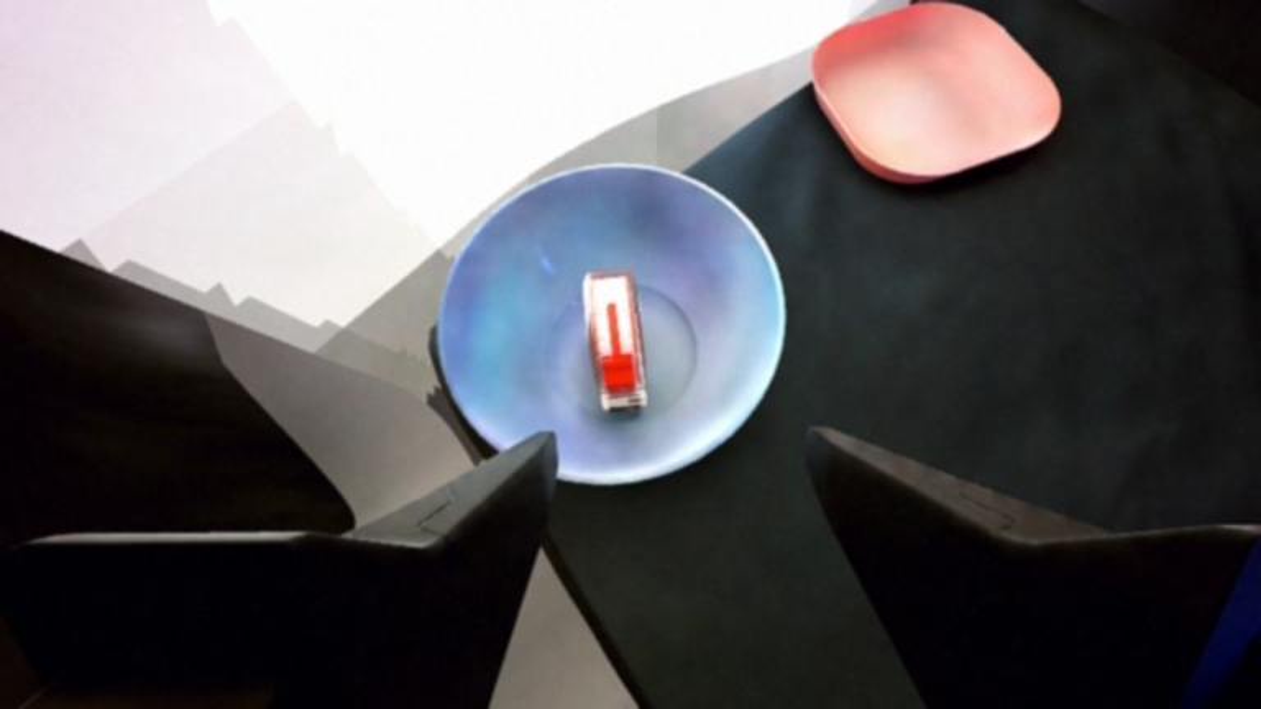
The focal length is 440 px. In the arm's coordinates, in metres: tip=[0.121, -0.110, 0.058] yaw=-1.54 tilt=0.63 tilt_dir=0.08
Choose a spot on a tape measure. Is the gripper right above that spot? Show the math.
Tape measure: pixel (613, 296)
Going straight down, the gripper lands at: (674, 466)
Gap right in the picture ≈ -0.024 m
Gap up in the picture ≈ 0.073 m
Picture right, in the arm's axes = (cos(yaw), sin(yaw)) = (cos(-1.54), sin(-1.54)) = (0.031, -1.000)
Picture up, in the arm's axes = (-sin(yaw), cos(yaw)) = (1.000, 0.031)
Move = gap right × picture right + gap up × picture up = -0.024 × (0.031, -1.000) + 0.073 × (1.000, 0.031) = (0.072, 0.026) m
Target = tip + move = (0.121, -0.110) + (0.072, 0.026) = (0.193, -0.084) m
Length of the move = √(0.072² + 0.026²) = 0.077 m
Lined up (within 0.02 m)? 0.077 ≥ 0.02, so no
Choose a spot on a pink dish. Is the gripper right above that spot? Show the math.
Pink dish: pixel (990, 100)
Going straight down, the gripper lands at: (674, 466)
Gap right in the picture ≈ 0.224 m
Gap up in the picture ≈ 0.243 m
Picture right, in the arm's axes = (cos(yaw), sin(yaw)) = (cos(-1.54), sin(-1.54)) = (0.031, -1.000)
Picture up, in the arm's axes = (-sin(yaw), cos(yaw)) = (1.000, 0.031)
Move = gap right × picture right + gap up × picture up = 0.224 × (0.031, -1.000) + 0.243 × (1.000, 0.031) = (0.250, -0.216) m
Target = tip + move = (0.121, -0.110) + (0.250, -0.216) = (0.371, -0.326) m
Length of the move = √(0.250² + (-0.216)²) = 0.330 m
Lined up (within 0.02 m)? 0.330 ≥ 0.02, so no
